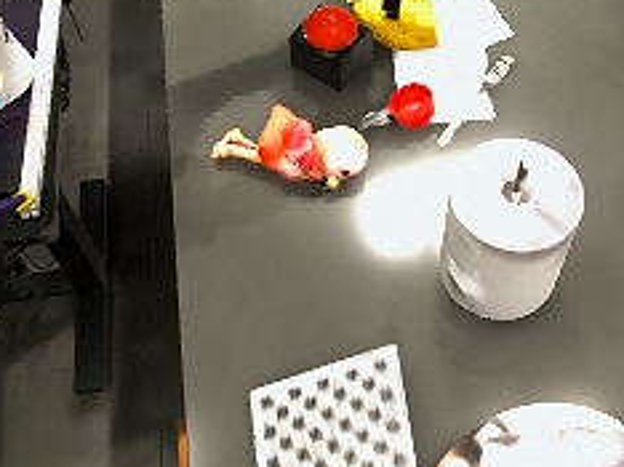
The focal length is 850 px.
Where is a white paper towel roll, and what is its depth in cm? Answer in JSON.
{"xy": [508, 246], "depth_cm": 102.8}
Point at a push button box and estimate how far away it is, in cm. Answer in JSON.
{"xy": [326, 30], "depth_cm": 136.5}
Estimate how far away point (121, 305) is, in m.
2.17
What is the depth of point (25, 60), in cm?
147.4
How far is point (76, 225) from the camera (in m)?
1.93
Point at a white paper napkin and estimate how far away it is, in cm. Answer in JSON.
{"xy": [473, 6], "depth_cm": 155.3}
